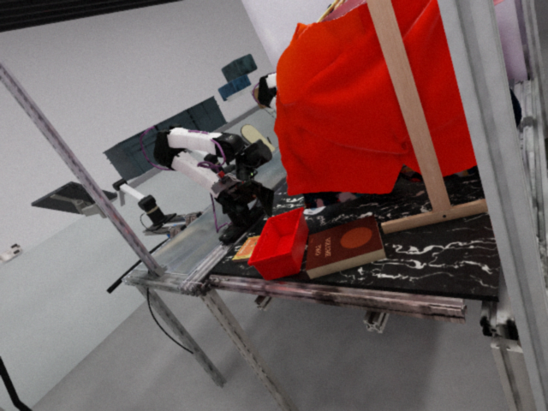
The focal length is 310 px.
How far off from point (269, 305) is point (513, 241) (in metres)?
0.60

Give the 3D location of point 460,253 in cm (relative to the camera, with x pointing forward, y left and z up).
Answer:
(54.3, -32.8, -8.5)

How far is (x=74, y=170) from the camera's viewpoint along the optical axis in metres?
0.95

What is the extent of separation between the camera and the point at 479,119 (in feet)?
0.85

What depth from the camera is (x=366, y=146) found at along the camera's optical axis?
651 mm

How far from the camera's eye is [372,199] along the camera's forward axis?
2.801ft

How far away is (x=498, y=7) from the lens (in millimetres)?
1101

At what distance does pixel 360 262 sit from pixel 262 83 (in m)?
1.04

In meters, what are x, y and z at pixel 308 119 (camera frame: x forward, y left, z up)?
(0.662, -0.075, 0.185)

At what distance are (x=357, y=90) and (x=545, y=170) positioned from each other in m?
0.46

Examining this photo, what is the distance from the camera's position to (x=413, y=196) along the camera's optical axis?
771 millimetres

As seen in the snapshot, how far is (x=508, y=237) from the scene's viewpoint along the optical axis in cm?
30.5

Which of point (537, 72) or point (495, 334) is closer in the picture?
point (495, 334)

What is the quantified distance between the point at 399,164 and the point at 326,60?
264 millimetres

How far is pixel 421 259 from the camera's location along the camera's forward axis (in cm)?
57.5

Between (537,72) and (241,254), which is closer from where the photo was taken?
(241,254)

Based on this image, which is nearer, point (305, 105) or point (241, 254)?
point (305, 105)
